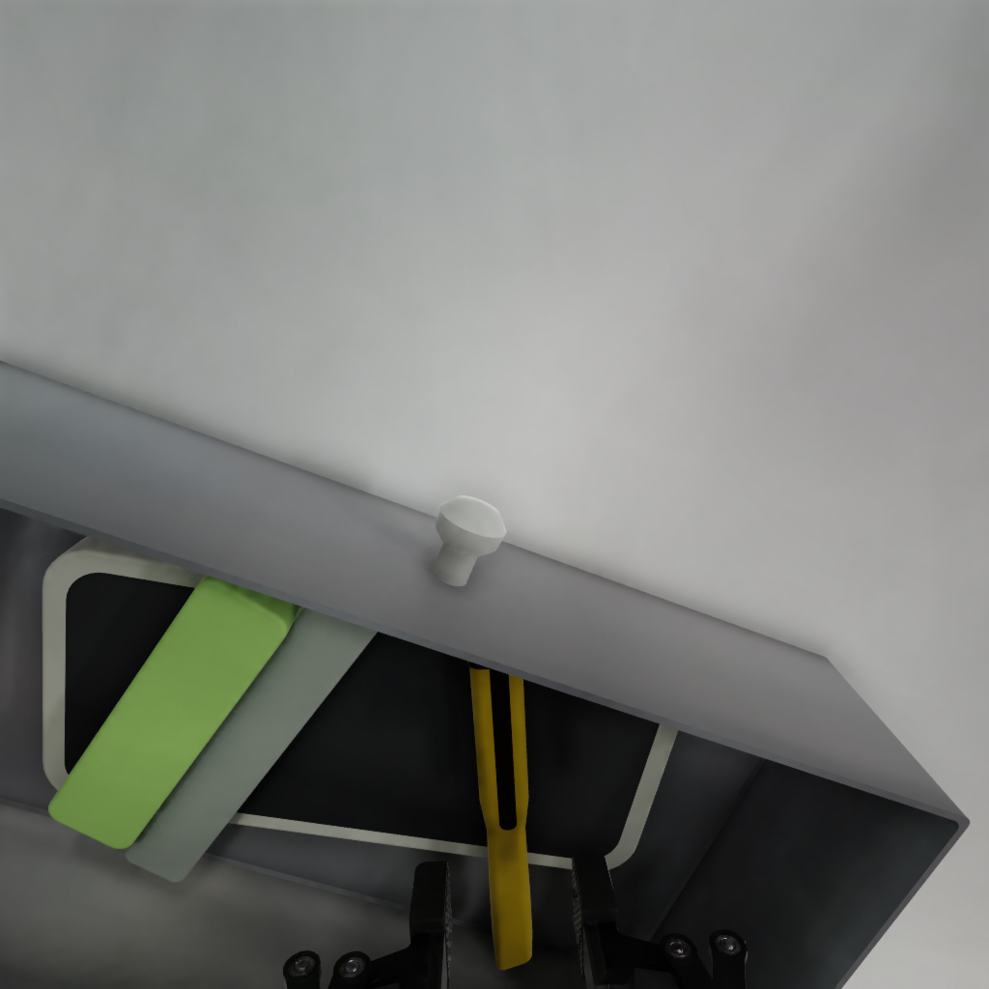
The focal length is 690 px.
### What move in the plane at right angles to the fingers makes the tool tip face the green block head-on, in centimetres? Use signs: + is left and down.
(8.2, -3.3)

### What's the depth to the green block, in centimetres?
16.3

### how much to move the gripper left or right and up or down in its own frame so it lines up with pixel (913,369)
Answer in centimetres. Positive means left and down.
(-9.8, -12.4)

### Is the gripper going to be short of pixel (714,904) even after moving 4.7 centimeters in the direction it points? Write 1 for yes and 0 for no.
0

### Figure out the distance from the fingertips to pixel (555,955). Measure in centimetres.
8.1

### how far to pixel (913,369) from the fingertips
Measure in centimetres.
16.0

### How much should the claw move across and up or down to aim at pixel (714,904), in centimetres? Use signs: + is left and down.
(-6.1, 3.0)

